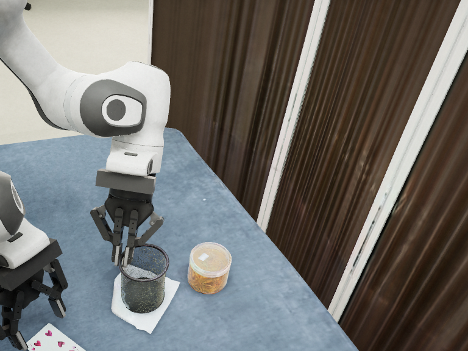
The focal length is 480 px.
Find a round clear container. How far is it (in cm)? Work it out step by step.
Pixel: (199, 283)
Edges: (187, 277), (226, 282)
Span in the image = √((226 - 187)² + (282 - 277)²) = 39 px
Physical span ≈ 7.8 cm
Distance = focal length · physical span / span in the image = 480 · 7.8 / 39 = 96.0 cm
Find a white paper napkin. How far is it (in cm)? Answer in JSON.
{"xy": [139, 319], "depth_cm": 86.4}
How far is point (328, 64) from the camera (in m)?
1.247
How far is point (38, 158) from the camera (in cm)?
118.3
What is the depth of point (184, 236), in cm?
104.8
